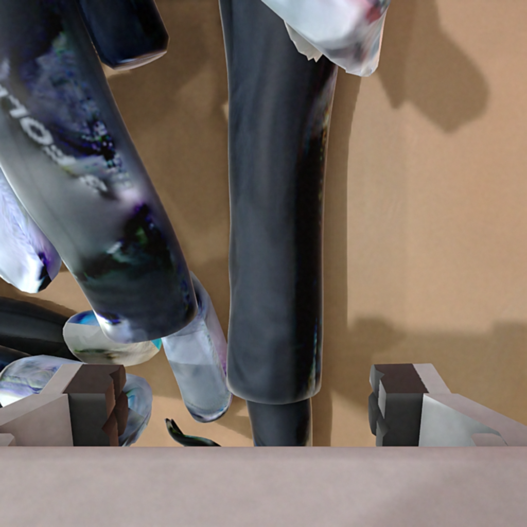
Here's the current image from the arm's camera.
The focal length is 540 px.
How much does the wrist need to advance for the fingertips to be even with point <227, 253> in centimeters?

17.2 centimetres

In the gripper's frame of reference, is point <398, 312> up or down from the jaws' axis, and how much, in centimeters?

3.0 centimetres down

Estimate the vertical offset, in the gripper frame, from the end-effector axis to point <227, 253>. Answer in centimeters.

1.2 centimetres down

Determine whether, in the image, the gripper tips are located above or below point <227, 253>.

below

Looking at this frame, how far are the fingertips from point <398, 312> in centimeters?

14.9 centimetres

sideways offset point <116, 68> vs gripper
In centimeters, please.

5.9 centimetres left

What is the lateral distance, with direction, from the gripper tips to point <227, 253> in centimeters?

1.7 centimetres left

